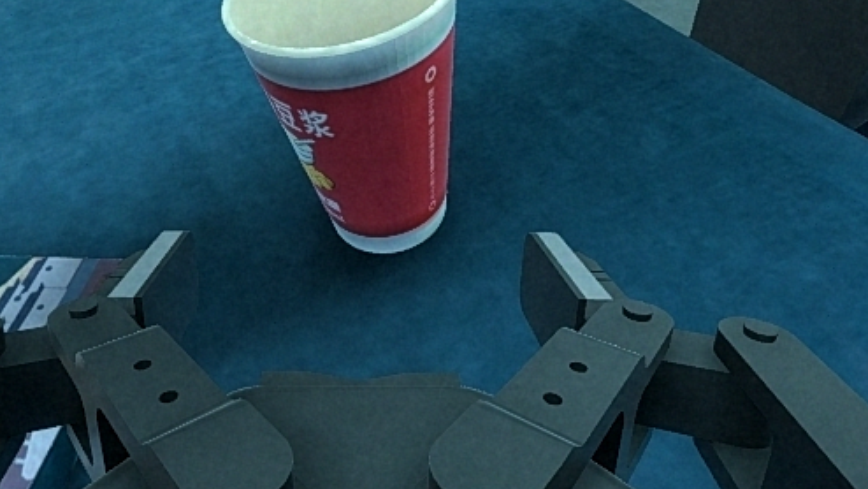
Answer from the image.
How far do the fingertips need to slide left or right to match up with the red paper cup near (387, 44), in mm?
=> right by 8
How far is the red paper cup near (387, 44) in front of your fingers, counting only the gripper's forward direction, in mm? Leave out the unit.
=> 26
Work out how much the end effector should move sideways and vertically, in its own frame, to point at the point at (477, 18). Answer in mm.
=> right by 74 and up by 55
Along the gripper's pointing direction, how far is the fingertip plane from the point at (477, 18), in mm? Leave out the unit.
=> 234
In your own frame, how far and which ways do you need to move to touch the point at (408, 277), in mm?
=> right by 21, down by 45 and forward by 76
